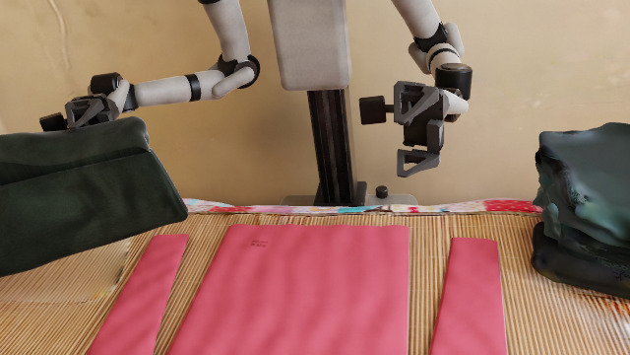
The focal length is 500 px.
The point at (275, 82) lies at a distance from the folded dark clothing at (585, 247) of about 1.11 meters.
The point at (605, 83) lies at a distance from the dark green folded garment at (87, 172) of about 1.42 meters.
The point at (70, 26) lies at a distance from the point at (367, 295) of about 1.40 meters.
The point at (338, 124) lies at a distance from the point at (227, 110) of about 0.52 meters.
